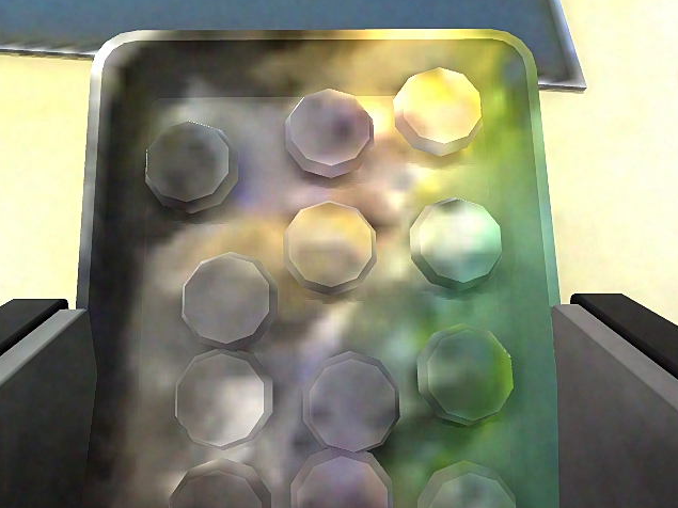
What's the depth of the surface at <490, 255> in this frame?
7.0 centimetres.
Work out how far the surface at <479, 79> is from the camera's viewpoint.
7.9 centimetres.
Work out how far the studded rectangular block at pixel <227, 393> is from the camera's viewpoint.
6.6 centimetres.
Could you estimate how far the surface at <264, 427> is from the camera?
7.1 centimetres.
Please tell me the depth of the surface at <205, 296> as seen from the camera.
6.8 centimetres.
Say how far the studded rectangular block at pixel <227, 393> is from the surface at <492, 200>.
4.8 centimetres.
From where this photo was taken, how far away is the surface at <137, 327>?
7.2 centimetres.
